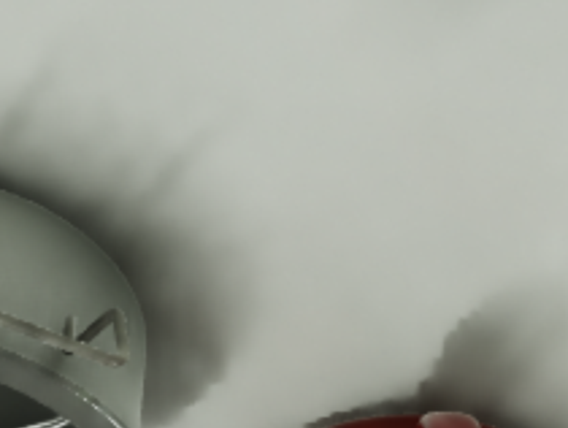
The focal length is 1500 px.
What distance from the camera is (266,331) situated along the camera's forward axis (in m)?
0.303

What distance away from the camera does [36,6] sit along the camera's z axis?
24.5 centimetres

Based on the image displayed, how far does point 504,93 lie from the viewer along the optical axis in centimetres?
25.7

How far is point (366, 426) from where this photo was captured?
315 mm

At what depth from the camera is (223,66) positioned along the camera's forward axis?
0.254m

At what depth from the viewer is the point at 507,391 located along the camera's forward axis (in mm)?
315

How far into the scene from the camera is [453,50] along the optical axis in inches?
9.88

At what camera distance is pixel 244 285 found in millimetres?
293

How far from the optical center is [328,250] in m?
0.286

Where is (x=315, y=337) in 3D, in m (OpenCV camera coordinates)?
(0.006, 0.025, 0.304)

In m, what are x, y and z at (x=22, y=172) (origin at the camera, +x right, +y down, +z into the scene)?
(-0.048, -0.008, 0.272)
